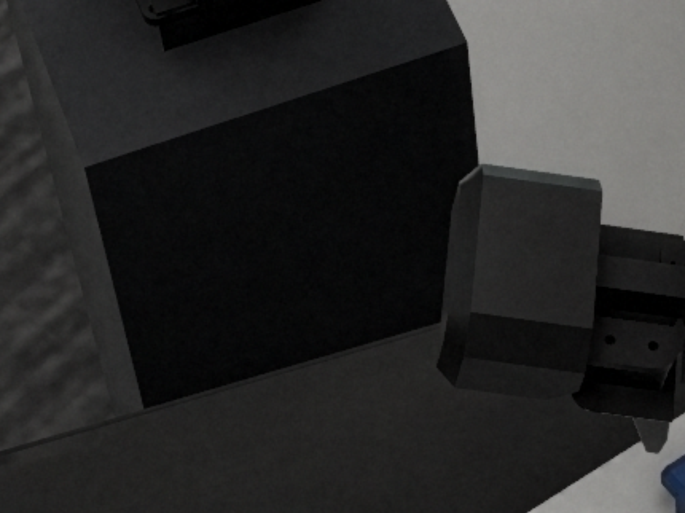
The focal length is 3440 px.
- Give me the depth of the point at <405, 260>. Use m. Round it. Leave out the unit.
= 1.3
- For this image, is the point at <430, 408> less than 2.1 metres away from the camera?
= yep
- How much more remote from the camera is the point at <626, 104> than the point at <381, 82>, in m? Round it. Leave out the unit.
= 0.6
